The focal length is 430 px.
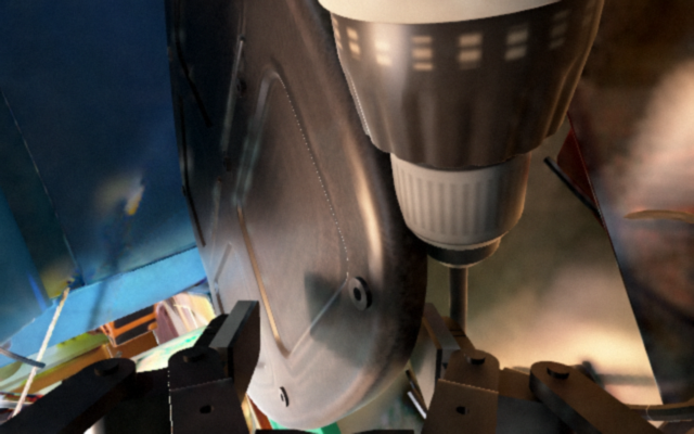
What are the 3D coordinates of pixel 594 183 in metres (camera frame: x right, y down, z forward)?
(0.063, -0.008, 0.109)

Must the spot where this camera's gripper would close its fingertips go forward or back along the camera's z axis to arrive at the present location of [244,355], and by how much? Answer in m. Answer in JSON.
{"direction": "back", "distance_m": 0.022}

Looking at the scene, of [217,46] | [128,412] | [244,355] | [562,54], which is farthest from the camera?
[217,46]

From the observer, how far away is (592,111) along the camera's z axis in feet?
0.339

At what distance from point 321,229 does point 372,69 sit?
7.4 cm

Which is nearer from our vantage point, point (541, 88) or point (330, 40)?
point (541, 88)

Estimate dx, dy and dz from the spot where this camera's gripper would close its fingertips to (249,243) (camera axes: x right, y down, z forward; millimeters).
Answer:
(-44, -26, 65)

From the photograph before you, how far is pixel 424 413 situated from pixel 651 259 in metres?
0.153

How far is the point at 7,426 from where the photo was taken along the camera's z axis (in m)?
0.080

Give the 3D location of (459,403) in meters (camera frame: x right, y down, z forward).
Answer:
(0.021, 0.036, 0.082)

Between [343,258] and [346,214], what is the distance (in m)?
0.018

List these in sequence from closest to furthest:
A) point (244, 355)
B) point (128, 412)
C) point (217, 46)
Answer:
point (128, 412)
point (244, 355)
point (217, 46)

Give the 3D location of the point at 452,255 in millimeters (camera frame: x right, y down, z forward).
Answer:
(27, 10, 109)

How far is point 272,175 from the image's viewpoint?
0.543ft

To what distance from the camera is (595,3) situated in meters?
0.063

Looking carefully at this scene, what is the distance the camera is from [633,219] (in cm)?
10.4

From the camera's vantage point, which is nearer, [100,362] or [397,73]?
[397,73]

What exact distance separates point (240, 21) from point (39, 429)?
13.5 centimetres

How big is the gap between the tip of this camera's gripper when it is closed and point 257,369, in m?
0.119

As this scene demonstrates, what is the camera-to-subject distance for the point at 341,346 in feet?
0.449

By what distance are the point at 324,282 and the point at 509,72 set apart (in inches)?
3.80

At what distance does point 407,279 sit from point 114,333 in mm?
667

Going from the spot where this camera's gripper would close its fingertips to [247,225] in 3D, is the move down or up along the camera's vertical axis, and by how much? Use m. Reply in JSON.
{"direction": "up", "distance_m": 0.036}

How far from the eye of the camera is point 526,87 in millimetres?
66

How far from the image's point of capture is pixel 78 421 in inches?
3.29

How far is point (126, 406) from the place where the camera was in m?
0.097

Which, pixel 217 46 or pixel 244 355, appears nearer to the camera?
pixel 244 355
